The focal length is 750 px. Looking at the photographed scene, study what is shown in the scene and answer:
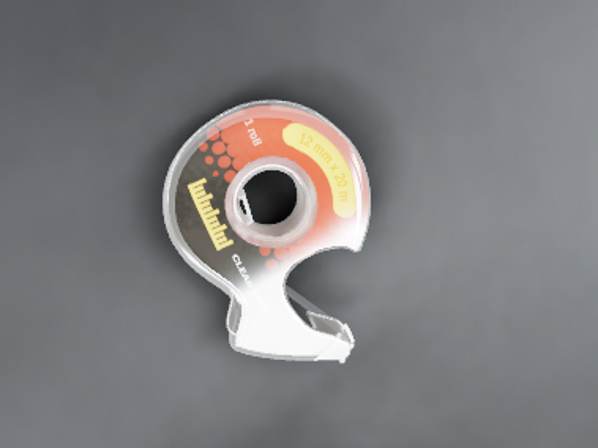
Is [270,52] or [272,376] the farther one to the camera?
[272,376]

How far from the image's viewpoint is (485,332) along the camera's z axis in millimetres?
276

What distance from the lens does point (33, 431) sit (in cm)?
27.9

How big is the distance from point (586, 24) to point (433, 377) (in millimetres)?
135

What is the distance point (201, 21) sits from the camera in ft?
0.821

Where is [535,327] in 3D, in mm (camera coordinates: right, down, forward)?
(88, 38, 276)

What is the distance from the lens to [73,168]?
0.850 ft

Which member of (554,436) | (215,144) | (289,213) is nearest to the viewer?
(215,144)

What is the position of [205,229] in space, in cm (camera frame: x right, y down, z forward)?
(-3.1, 0.2, 24.9)

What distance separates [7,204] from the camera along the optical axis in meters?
0.261

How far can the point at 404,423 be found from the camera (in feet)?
0.928

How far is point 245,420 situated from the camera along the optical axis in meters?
0.281

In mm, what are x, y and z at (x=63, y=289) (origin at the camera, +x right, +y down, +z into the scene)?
(-84, 24, 268)

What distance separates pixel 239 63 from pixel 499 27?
0.088 metres

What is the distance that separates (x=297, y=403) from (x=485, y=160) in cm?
11.2

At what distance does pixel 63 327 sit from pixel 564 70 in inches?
7.77

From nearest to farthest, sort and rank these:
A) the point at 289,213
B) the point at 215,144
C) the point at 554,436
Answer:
the point at 215,144 < the point at 289,213 < the point at 554,436

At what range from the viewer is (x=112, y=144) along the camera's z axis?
0.845 feet

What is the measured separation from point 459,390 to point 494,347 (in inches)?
0.82

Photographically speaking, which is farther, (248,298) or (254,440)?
(254,440)

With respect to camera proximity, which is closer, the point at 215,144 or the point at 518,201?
the point at 215,144

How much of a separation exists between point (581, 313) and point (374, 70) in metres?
0.117

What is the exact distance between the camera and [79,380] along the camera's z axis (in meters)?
0.275
